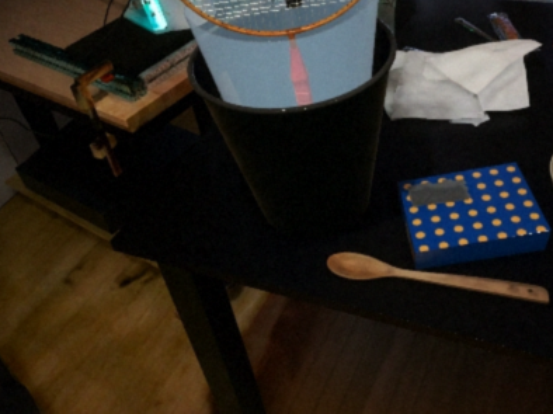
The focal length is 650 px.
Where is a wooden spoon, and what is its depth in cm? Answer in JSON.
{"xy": [372, 270], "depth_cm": 92.3}
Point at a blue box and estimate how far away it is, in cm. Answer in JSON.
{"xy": [497, 229], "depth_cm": 91.6}
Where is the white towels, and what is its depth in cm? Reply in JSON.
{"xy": [420, 101], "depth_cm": 120.4}
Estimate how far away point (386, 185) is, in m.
1.063
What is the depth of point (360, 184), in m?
0.940
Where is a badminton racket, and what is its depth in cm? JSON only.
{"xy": [298, 31], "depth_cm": 89.2}
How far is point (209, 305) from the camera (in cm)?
119.5
